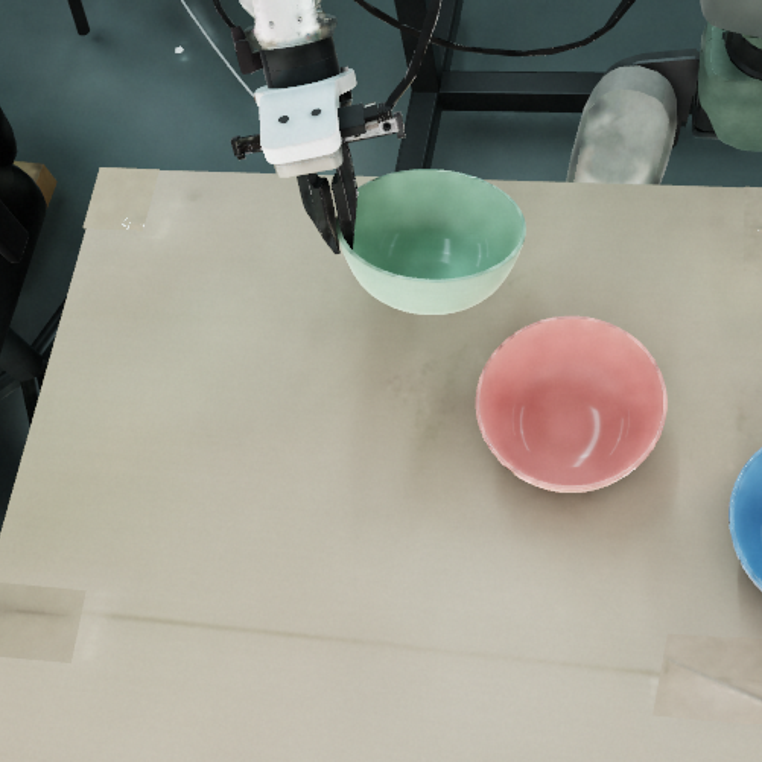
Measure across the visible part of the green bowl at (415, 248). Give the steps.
Real size ~ 12.8 cm
Edge pixels: (339, 241), (524, 241)
Size in the image = 524 - 339 = 185 px
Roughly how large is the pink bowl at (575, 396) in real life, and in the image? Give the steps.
Real size ~ 13.1 cm
Edge pixels: (506, 467), (635, 338)
Size in the image = sqrt((635 - 506)**2 + (467 - 338)**2) = 182 px
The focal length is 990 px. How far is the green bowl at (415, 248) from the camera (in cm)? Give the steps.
Depth = focal length * real size / size in the image = 990 * 12.8 / 185 = 68.5 cm
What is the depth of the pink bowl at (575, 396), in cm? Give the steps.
Depth = focal length * real size / size in the image = 990 * 13.1 / 182 = 71.3 cm
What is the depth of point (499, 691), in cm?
69.2
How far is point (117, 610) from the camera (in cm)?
74.8
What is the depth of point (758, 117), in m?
0.93
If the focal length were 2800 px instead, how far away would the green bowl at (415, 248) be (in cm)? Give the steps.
Depth = focal length * real size / size in the image = 2800 * 12.8 / 185 = 193.7 cm
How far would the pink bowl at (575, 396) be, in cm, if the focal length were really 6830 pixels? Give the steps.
Depth = focal length * real size / size in the image = 6830 * 13.1 / 182 = 491.6 cm
